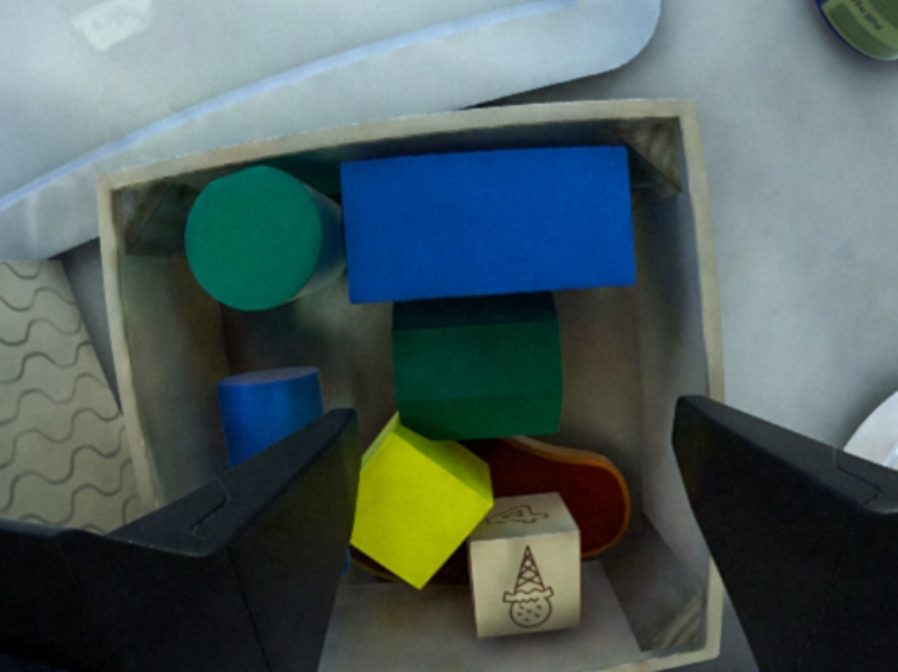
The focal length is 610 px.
the long blue block at (435,246) real width: 1.1 in
the long blue block at (435,246) long side: 2.3 in
the cream cube block at (506,575) depth (from camera): 5.5 in
